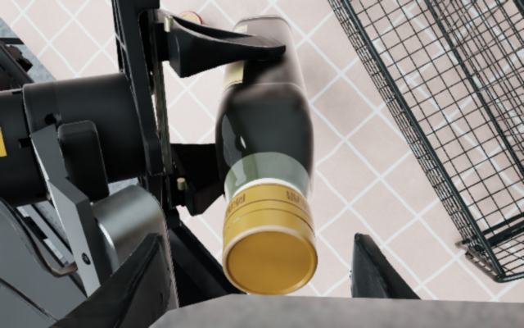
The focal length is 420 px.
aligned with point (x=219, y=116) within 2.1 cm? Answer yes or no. no
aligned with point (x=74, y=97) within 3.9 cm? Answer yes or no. no
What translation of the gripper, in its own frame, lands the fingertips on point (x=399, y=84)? right: 12.2 cm, then down: 2.5 cm, then forward: 24.1 cm
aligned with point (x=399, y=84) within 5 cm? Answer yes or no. no
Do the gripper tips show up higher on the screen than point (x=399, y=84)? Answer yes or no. no
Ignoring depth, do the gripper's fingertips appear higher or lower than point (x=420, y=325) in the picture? higher
